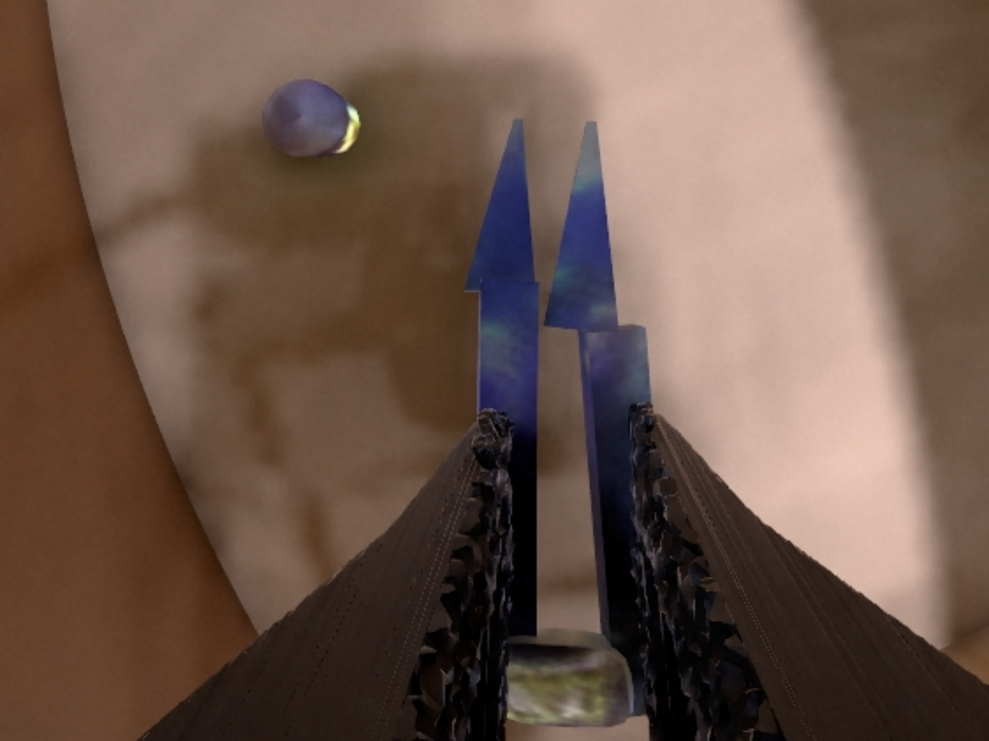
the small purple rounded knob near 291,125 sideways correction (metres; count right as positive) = -0.053
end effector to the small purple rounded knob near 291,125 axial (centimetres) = 5.2
